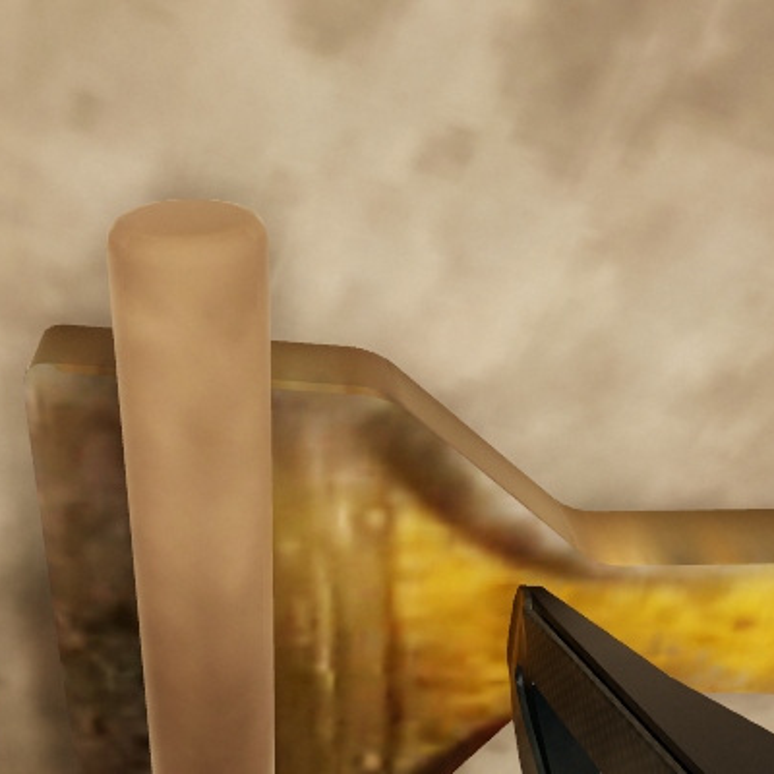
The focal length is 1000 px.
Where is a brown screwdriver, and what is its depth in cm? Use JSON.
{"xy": [221, 662], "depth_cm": 13.2}
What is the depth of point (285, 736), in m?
0.165
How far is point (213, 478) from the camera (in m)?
0.119
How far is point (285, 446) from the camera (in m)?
0.139
